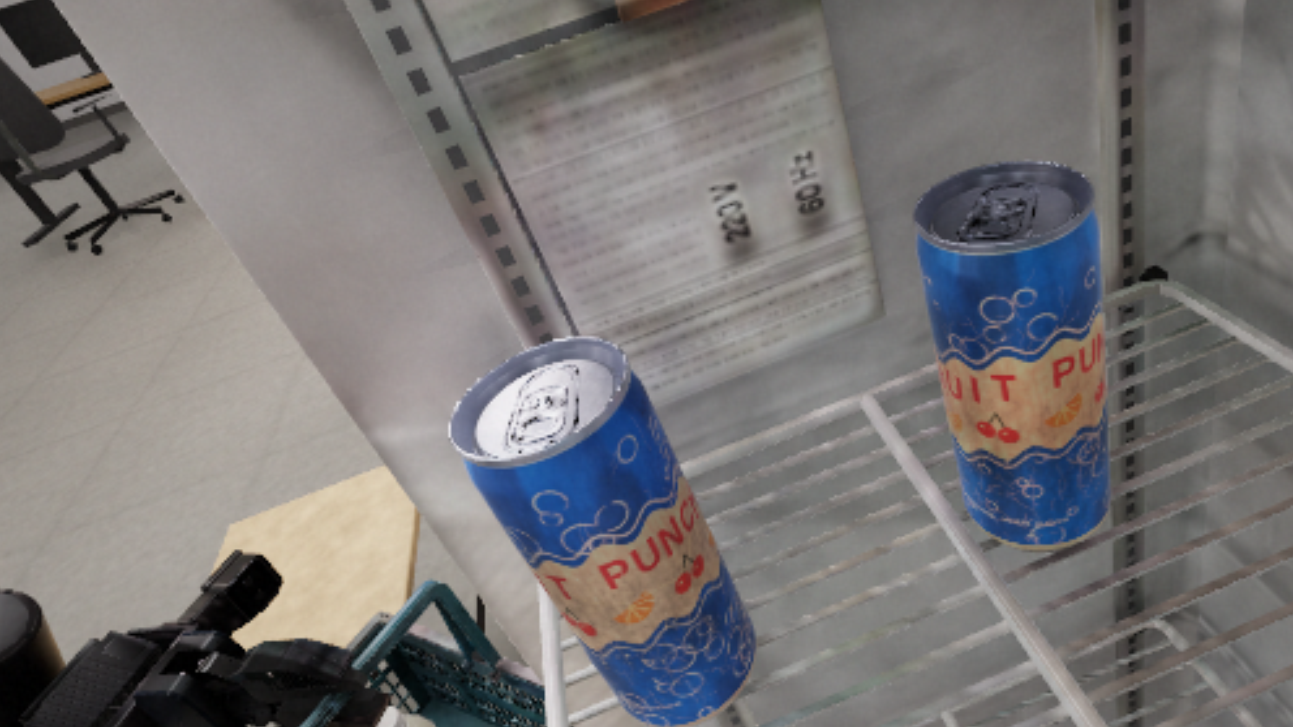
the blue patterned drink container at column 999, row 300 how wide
5.1 cm

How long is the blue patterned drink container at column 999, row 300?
13.6 cm

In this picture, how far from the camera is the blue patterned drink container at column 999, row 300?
23.0 cm

